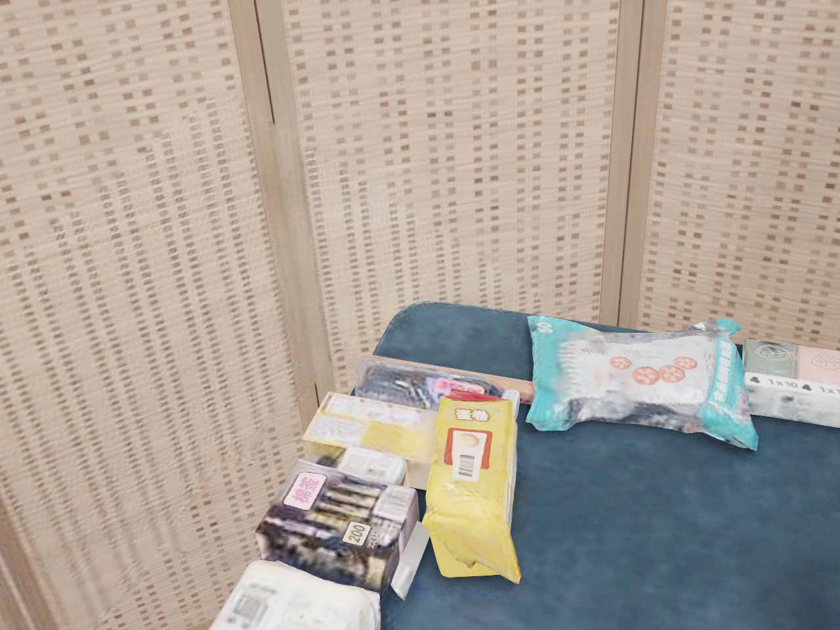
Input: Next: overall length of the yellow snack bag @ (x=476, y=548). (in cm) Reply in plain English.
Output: I'd guess 18.0 cm.
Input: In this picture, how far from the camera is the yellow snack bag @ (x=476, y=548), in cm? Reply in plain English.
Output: Roughly 82.8 cm from the viewpoint.
